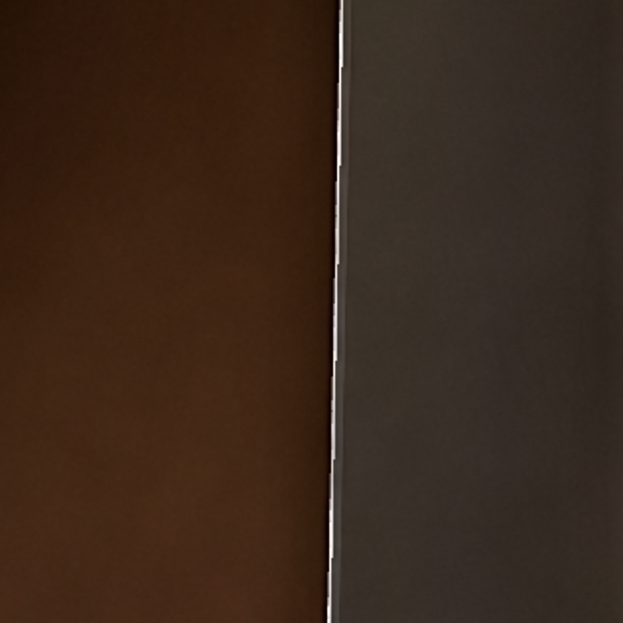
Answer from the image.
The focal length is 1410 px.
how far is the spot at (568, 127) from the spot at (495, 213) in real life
Straight line: 0.4in.
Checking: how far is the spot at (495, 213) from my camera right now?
I'd say 4.5in.
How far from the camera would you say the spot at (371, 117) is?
Roughly 4.5in from the viewpoint.
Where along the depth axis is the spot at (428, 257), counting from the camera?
Somewhere near 4.5in.
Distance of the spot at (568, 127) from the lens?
Roughly 4.5in from the viewpoint.
